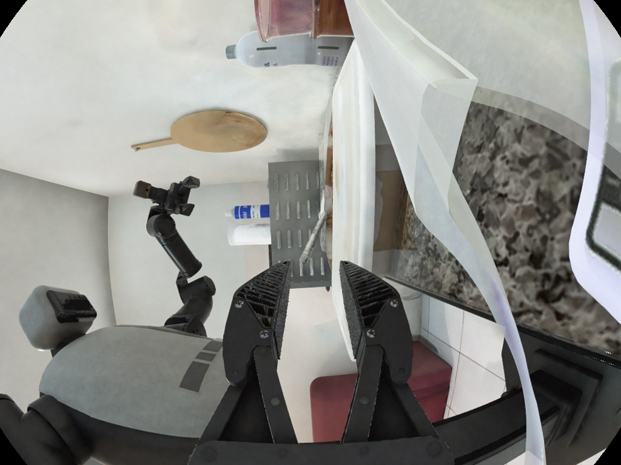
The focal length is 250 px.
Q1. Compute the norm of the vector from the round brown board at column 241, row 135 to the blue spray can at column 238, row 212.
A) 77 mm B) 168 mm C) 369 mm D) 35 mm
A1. C

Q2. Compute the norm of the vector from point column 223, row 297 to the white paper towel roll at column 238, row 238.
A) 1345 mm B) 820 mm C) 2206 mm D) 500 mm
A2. B

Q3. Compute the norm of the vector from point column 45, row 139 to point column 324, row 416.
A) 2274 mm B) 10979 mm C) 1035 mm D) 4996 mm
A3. A

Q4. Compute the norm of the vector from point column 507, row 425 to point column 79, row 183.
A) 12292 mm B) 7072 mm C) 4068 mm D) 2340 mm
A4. D

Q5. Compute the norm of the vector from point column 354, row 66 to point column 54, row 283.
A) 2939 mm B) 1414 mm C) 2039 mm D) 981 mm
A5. C

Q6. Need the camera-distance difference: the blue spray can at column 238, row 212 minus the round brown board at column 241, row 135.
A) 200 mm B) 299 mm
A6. A

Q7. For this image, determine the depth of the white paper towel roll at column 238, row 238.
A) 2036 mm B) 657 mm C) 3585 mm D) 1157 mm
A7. D

